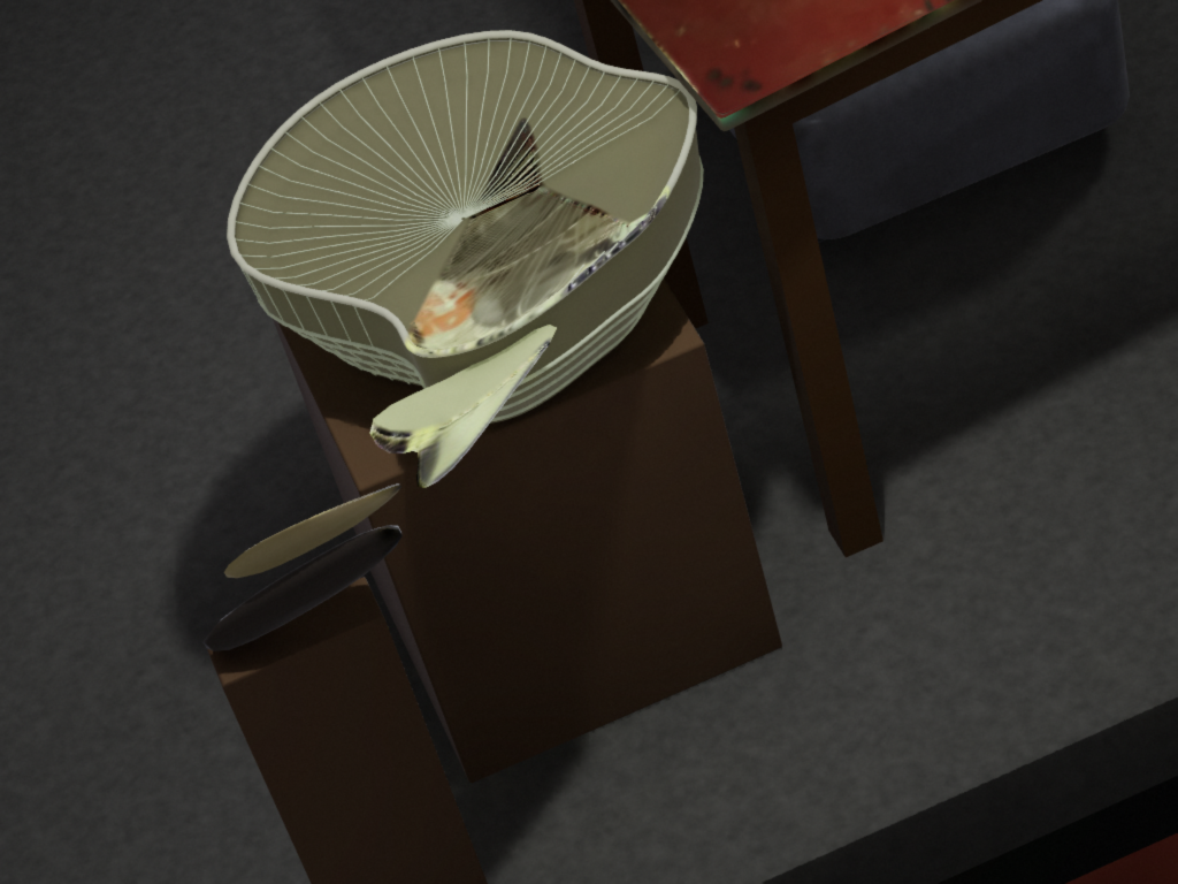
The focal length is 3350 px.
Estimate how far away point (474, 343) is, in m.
3.349
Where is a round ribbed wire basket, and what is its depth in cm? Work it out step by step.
Location: (491, 241)
Opposite edges: (315, 343), (649, 72)
Size in pixels = √((649 - 315)² + (343 - 72)²) = 430 px
Physical size ≈ 46.1 cm
Distance = focal length · physical size / size in pixels = 3350 · 46.1 / 430 = 359.2 cm
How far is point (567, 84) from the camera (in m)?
3.623
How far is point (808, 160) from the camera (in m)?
4.191
